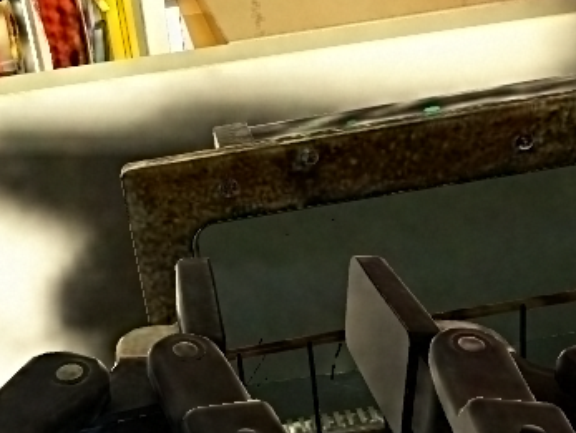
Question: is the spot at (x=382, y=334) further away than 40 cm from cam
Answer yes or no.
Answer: no

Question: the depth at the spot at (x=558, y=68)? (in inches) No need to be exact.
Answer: The depth is 16 in.

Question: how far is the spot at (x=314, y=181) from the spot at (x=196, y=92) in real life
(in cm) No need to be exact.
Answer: Somewhere around 8 cm.

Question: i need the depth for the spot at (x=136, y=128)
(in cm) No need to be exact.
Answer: Its depth is about 38 cm.

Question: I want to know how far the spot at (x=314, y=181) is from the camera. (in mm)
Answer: 340 mm from the camera.

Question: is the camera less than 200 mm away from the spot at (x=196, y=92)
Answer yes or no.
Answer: no

